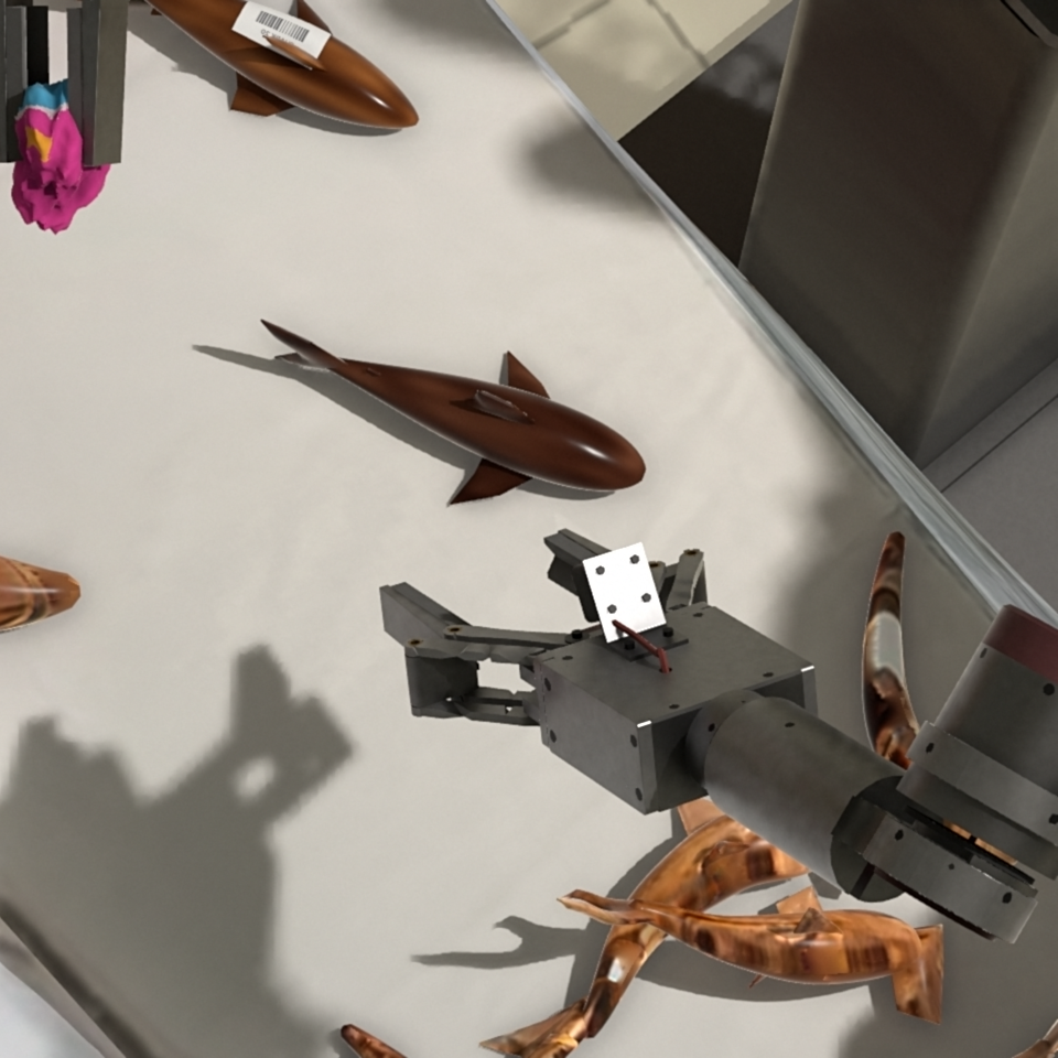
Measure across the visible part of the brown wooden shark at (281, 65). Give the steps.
Actual span ≈ 4.9 cm
Edges: (277, 113), (287, 14)
Span in pixels = sqrt((287 - 277)^2 + (113 - 14)^2) = 100 px
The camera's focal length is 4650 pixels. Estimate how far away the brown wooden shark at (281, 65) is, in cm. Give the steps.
Depth = focal length * actual span / span in pixels = 4650 * 4.9 / 100 = 227.8 cm
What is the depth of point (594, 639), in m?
1.856
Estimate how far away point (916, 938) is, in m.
2.108
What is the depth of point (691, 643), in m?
1.843
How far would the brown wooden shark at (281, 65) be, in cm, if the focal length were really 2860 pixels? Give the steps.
Depth = focal length * actual span / span in pixels = 2860 * 4.9 / 100 = 140.1 cm
